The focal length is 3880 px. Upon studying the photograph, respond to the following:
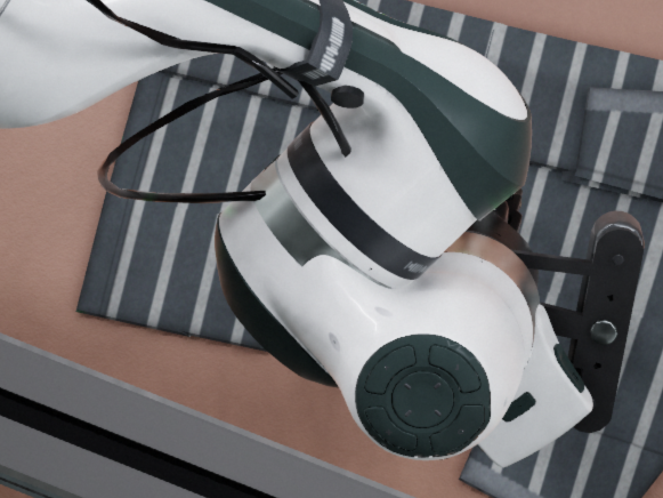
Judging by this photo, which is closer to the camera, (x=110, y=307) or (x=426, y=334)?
(x=426, y=334)

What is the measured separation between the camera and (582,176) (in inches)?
94.18

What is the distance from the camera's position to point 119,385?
1198mm

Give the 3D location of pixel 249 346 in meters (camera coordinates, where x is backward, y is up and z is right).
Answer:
(-2.389, -0.060, -0.050)

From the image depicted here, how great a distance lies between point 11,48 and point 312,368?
0.267m

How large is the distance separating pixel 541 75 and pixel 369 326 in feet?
1.558

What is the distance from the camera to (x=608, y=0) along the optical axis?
2428 millimetres

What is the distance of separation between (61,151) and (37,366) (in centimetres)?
123.2

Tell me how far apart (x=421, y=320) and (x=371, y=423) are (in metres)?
0.059

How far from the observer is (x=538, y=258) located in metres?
2.135

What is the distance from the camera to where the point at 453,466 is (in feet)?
7.776

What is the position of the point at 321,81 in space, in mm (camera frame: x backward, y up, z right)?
(-1939, 84, -5)

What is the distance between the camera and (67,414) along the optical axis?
1.197 metres

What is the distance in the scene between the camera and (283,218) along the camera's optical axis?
1996 millimetres

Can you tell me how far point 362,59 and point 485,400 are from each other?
0.609 ft

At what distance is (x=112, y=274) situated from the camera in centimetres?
240.2

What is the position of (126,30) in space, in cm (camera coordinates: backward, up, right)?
(-188.5, 10.6, -10.0)

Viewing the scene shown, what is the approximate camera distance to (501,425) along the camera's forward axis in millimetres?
2124

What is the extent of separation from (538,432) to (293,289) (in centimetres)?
20.4
